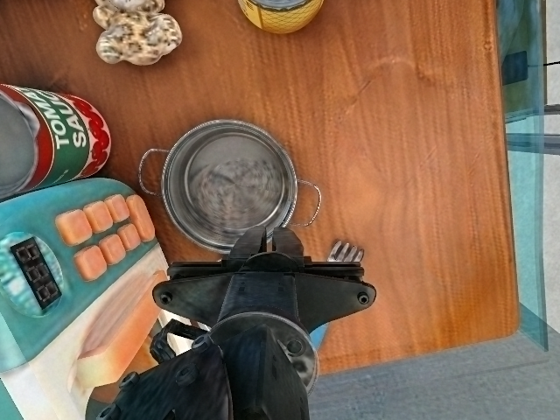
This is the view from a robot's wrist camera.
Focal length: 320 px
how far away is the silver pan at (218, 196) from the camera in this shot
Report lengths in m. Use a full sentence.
Seen from the camera, the silver pan at (218, 196) lies at a depth of 0.266m.

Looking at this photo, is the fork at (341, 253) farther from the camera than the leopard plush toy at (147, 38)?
Yes.

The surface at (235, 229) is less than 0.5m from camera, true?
Yes.

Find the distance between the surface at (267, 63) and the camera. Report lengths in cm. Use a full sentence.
The surface at (267, 63) is at a depth of 24.2cm.

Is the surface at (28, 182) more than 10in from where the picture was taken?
No.

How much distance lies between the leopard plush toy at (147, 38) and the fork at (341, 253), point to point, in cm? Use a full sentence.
The leopard plush toy at (147, 38) and the fork at (341, 253) are 21.5cm apart.

